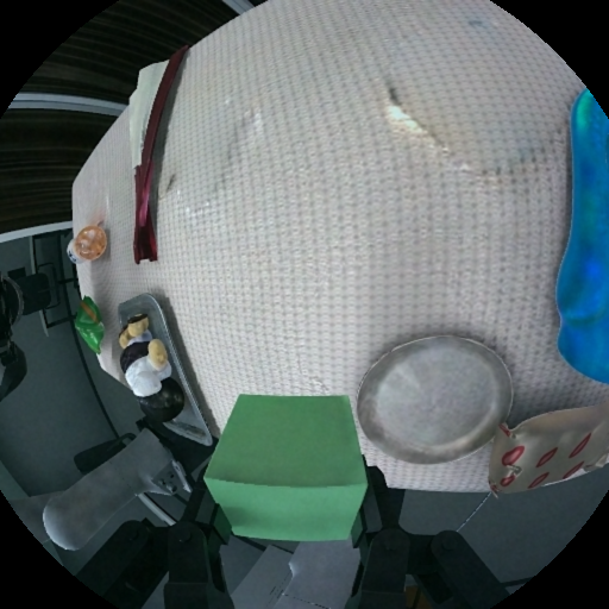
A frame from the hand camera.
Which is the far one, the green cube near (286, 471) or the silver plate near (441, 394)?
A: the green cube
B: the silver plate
B: the silver plate
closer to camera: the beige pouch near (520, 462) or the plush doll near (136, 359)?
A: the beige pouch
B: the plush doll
A: the beige pouch
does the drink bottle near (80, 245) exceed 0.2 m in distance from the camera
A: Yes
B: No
A: Yes
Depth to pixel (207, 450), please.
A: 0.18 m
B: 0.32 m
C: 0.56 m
C: 0.56 m
